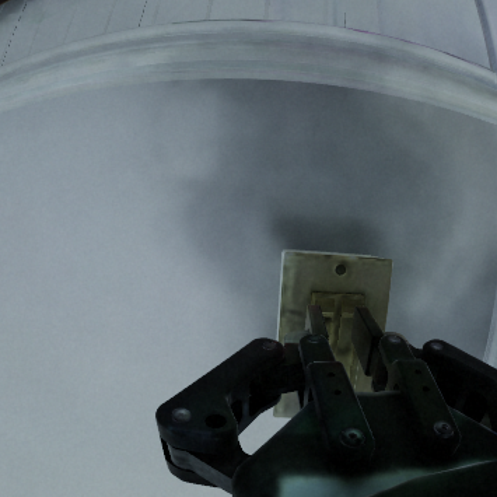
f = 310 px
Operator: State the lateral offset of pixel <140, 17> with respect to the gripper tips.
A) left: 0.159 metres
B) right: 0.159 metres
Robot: A
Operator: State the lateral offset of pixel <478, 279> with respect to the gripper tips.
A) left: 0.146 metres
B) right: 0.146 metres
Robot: B
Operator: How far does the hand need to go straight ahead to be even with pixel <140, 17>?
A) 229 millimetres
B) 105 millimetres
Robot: B
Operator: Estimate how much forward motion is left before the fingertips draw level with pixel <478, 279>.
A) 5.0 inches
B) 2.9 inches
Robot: B
